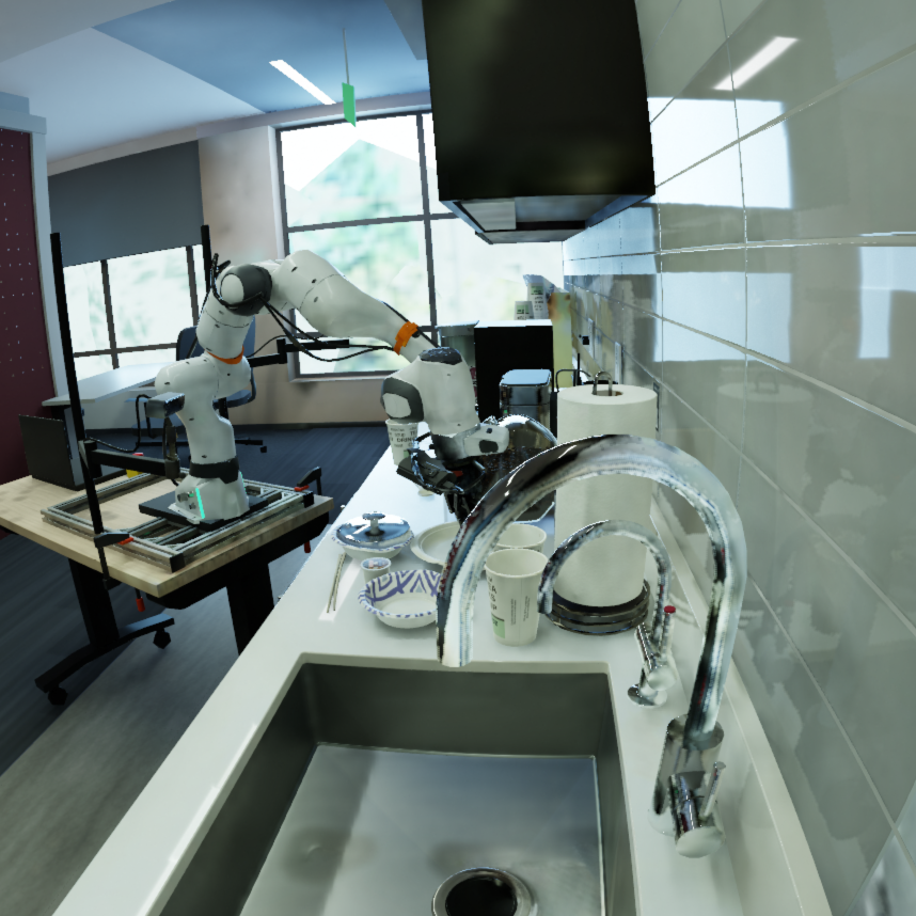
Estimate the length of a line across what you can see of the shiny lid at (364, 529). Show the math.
Physical size: about 12.9 cm
Edge pixels: (339, 529), (411, 529)
Size in the image = 411 - 339 = 72 px
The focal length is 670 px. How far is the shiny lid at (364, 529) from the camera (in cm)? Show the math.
Distance from the camera = focal length * physical size / size in the image = 670 * 12.9 / 72 = 120.0 cm
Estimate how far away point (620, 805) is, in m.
0.61
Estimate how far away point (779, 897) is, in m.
0.34
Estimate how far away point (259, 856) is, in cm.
70.7
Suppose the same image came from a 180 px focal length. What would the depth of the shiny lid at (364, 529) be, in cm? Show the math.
Distance from the camera = focal length * physical size / size in the image = 180 * 12.9 / 72 = 32.2 cm
